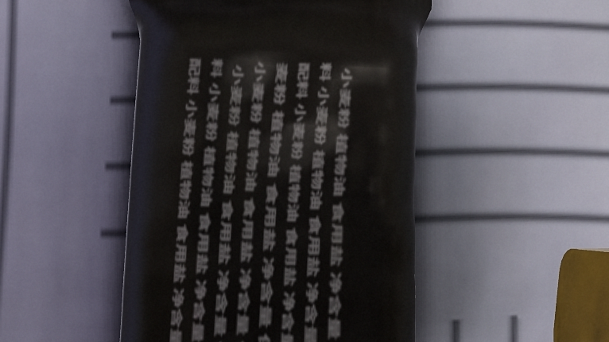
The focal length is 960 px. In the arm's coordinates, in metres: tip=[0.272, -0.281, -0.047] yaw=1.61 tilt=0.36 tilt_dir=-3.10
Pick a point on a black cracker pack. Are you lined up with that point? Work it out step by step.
Black cracker pack: pixel (318, 219)
Spot straight below the gripper: (249, 266)
Gap right in the picture ≈ 0.012 m
Gap up in the picture ≈ 0.009 m
Picture right, in the arm's axes = (cos(yaw), sin(yaw)) = (cos(1.61), sin(1.61)) = (-0.039, 0.999)
Picture up, in the arm's axes = (-sin(yaw), cos(yaw)) = (-0.999, -0.039)
Move = gap right * picture right + gap up * picture up = 0.012 * (-0.039, 0.999) + 0.009 * (-0.999, -0.039) = (-0.009, 0.012) m
Goal = tip + move = (0.272, -0.281) + (-0.009, 0.012) = (0.263, -0.269) m
Distance to move = sqrt((-0.009)^2 + 0.012^2) = 0.015 m
Lined up (within 0.02 m)? 0.015 < 0.02, so yes
